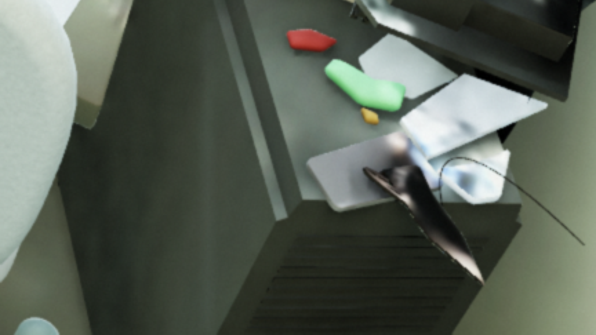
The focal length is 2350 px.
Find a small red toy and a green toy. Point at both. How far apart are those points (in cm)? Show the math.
Small red toy: at (305, 40), depth ~ 247.3 cm
Green toy: at (377, 98), depth ~ 244.7 cm
Difference in the image plane ~ 9.7 cm
Depth difference = 247.3 - 244.7 = 2.6 cm
Total distance = sqrt(difference in the image plane**2 + depth difference**2) = sqrt(9.7**2 + 2.6**2) = 10.0 cm
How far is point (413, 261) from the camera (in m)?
2.475
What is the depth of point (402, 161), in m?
2.411
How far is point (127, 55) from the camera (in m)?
2.781
